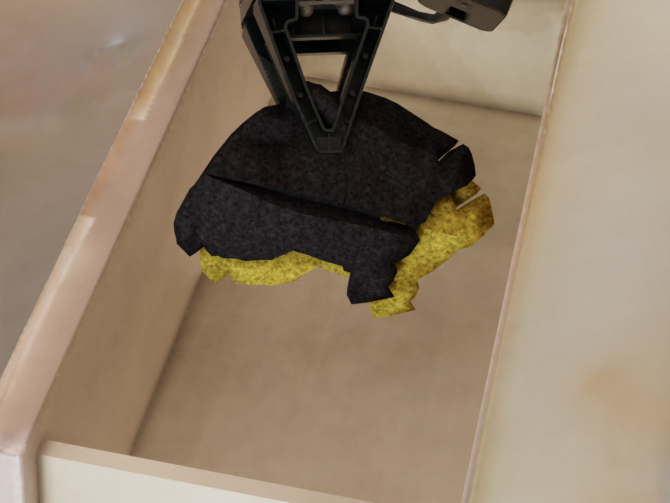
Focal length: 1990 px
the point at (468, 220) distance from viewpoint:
982 mm
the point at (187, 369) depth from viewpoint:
1212 mm
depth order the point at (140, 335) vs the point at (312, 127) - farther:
the point at (140, 335)
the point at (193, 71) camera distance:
1144 mm
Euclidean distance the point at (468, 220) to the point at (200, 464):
262 mm
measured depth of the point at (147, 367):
1162 mm
